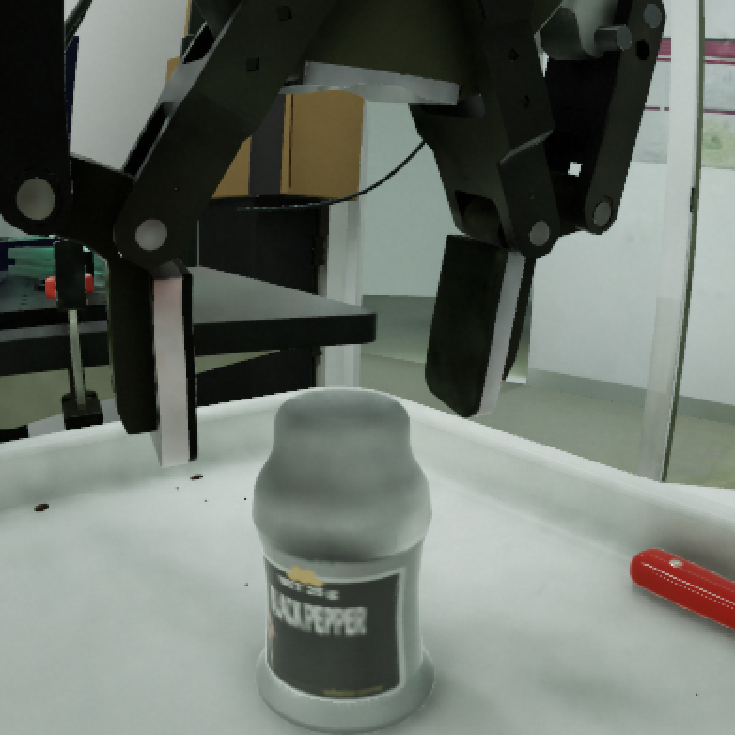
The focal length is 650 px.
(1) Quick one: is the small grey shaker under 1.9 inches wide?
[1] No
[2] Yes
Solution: 2
